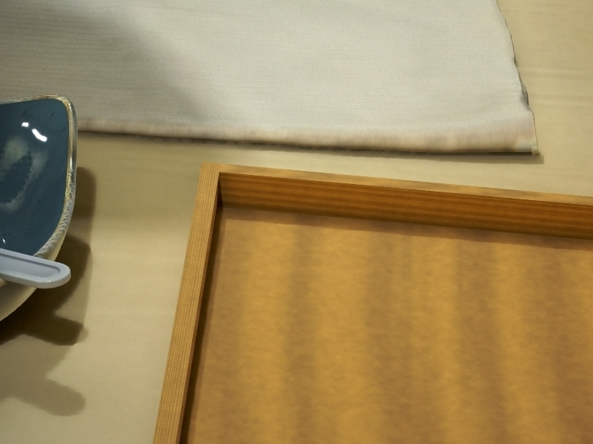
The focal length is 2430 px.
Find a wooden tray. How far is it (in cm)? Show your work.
Position in the image: (359, 198)
Opposite edges: (485, 230), (489, 187)
Size in the image = √((489 − 485)² + (230 − 187)²) = 43 px
Physical size ≈ 1.9 cm
Depth = focal length × physical size / size in the image = 2430 × 1.9 / 43 = 107.4 cm
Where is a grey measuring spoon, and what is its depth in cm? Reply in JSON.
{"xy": [24, 274], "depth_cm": 91.8}
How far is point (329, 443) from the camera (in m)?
0.894
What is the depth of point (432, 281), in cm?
100.6
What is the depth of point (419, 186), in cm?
104.3
